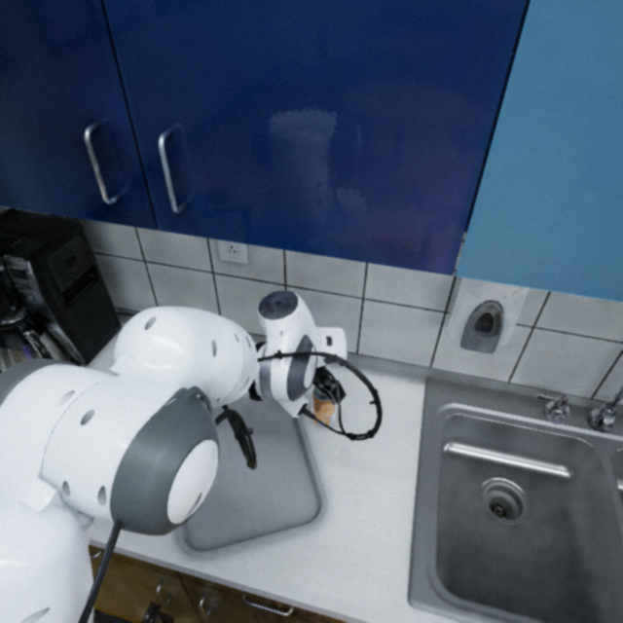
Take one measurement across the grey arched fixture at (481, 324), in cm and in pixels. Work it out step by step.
Physical size ≈ 7.5 cm
Opposite edges: (466, 321), (502, 330)
Size in the image = √((502 − 466)² + (330 − 321)²) = 37 px
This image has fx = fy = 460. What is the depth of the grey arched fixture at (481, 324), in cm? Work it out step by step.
Depth = focal length × physical size / size in the image = 460 × 7.5 / 37 = 93.2 cm
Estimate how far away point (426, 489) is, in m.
0.99
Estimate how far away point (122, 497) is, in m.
0.33
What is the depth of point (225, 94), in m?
0.53
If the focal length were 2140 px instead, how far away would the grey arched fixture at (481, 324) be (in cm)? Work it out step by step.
Depth = focal length × physical size / size in the image = 2140 × 7.5 / 37 = 433.8 cm
